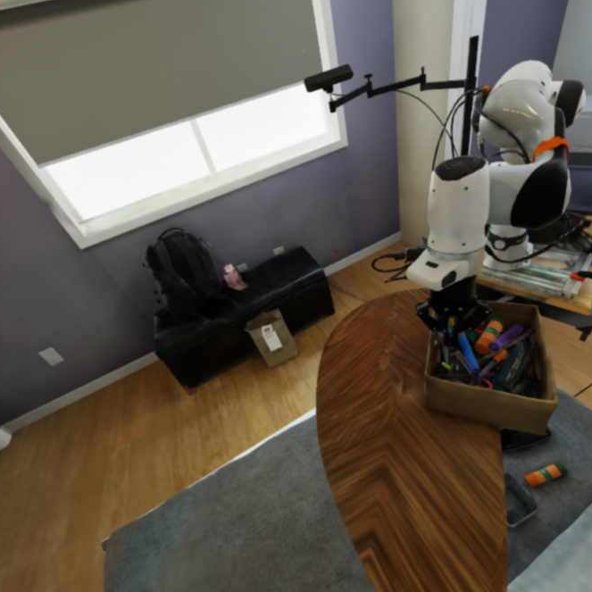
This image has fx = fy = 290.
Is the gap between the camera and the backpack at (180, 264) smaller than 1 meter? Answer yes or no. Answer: no
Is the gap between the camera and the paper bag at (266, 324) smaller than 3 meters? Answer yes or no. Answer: yes
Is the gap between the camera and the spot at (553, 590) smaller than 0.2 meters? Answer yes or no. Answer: no
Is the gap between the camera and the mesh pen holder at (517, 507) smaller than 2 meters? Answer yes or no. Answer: yes
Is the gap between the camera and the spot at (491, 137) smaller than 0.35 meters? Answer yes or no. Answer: no
